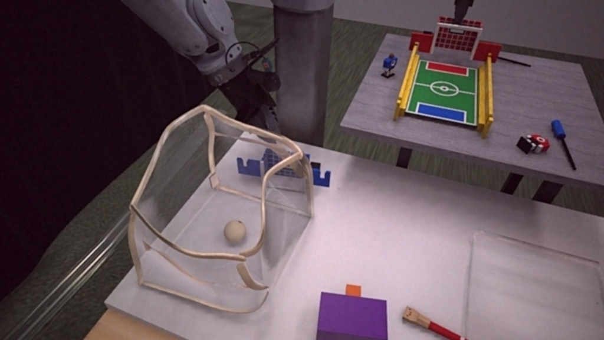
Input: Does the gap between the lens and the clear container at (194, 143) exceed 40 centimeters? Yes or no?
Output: yes
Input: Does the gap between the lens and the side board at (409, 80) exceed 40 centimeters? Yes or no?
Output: yes
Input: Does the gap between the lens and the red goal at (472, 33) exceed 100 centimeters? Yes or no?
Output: no
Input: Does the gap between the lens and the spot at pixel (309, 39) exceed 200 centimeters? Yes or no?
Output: no
